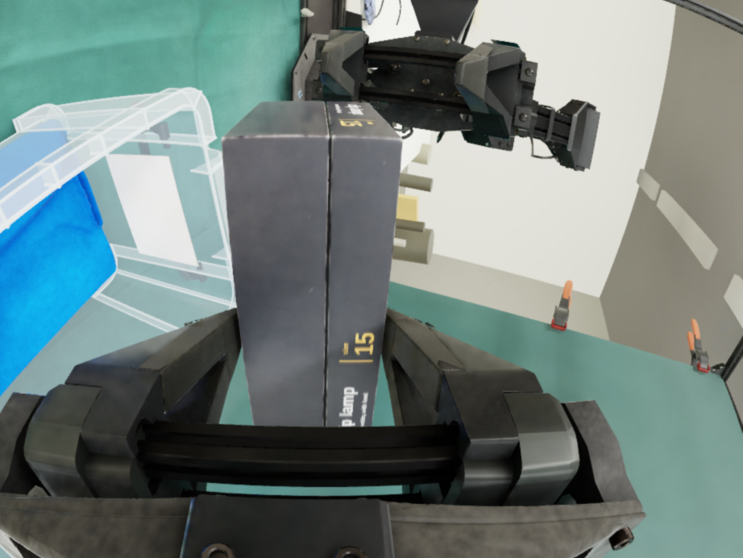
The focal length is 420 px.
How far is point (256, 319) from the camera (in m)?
0.145
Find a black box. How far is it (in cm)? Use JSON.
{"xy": [289, 195], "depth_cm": 12.0}
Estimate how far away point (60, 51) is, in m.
0.244
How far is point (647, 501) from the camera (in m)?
0.473
